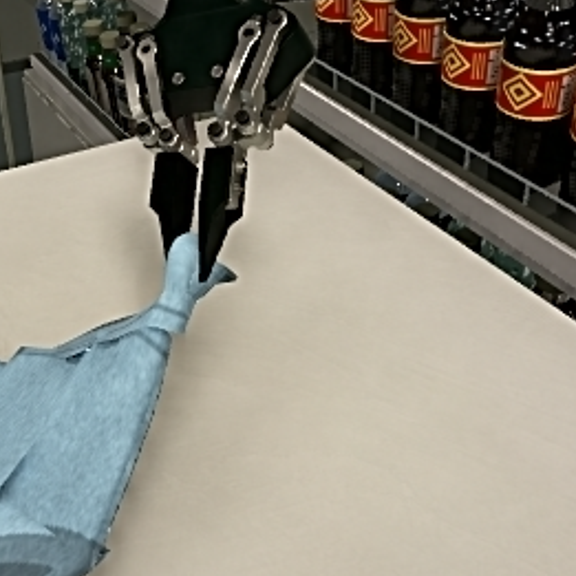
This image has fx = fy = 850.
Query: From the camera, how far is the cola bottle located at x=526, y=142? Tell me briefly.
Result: I'd say 76.1 centimetres.
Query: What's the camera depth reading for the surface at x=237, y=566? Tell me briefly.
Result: Maybe 38.9 centimetres.
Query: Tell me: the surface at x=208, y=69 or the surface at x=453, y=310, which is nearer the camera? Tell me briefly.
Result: It looks like the surface at x=208, y=69 is nearer.
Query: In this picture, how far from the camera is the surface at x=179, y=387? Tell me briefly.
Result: About 47.8 centimetres.
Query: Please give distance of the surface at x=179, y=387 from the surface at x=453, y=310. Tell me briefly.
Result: Around 18.3 centimetres, point to point.
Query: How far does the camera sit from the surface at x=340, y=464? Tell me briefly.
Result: Approximately 44.1 centimetres.
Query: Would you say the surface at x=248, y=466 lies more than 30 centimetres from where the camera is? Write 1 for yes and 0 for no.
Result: 1
